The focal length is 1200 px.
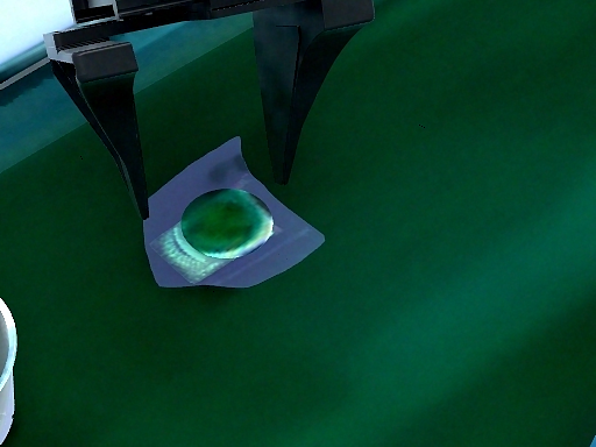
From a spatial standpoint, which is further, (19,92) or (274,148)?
(19,92)

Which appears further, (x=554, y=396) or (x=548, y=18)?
(x=548, y=18)

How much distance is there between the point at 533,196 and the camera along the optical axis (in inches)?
22.10

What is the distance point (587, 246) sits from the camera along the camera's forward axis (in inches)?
21.47

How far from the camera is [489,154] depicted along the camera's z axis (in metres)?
0.58

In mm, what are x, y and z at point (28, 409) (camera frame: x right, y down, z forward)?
(-108, 74, 482)

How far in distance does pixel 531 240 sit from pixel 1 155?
248 millimetres

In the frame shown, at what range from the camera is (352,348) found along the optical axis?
1.662ft

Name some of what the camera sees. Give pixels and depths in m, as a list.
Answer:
- small zip bag (245, 243): 0.511 m

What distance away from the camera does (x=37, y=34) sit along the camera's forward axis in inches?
22.86

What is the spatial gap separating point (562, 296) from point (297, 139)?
136 millimetres

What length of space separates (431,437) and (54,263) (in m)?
0.18

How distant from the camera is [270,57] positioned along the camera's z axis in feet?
1.66

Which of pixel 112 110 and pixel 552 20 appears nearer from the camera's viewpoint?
pixel 112 110

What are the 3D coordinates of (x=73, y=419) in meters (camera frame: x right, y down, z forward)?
(-0.090, 0.078, 0.480)

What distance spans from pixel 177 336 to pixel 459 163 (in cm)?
16.2

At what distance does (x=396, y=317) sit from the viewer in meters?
0.52

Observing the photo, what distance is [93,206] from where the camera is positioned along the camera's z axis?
545mm
